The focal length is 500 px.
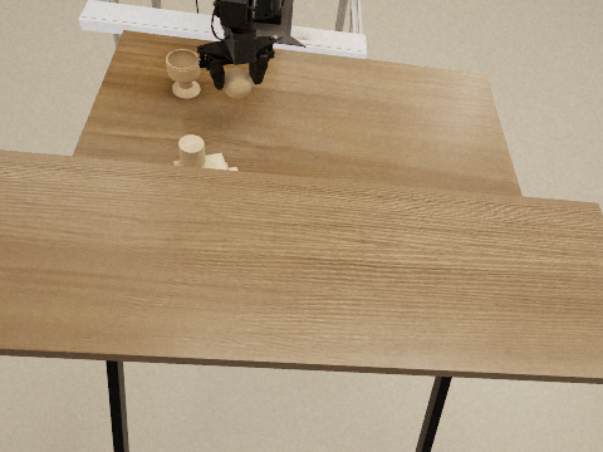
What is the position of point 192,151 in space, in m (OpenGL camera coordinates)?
(-0.126, 0.087, -0.586)

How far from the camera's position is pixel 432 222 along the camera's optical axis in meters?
0.500

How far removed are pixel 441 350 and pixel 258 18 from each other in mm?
695

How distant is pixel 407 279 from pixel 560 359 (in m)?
0.150

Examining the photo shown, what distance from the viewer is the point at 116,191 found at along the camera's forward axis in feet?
1.595

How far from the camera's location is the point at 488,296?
1.496 ft

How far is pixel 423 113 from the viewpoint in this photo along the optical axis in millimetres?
797

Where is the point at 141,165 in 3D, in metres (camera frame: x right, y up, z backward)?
(-0.160, 0.061, -0.508)

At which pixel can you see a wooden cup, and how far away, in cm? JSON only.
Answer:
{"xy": [181, 59], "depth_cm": 74.6}

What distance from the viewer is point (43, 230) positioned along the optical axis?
17.89 inches

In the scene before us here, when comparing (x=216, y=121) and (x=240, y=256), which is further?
(x=216, y=121)

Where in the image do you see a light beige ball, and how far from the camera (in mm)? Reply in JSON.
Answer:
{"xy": [243, 86], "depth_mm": 676}

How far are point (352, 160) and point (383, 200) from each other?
0.730ft

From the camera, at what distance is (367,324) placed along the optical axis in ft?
1.409

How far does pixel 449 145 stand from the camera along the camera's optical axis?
761 mm

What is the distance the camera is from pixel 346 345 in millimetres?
416

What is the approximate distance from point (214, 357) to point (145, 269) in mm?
103

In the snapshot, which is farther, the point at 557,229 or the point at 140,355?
the point at 557,229

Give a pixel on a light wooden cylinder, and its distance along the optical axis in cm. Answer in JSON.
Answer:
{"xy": [192, 157], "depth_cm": 59.2}

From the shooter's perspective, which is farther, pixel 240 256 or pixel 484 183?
pixel 484 183
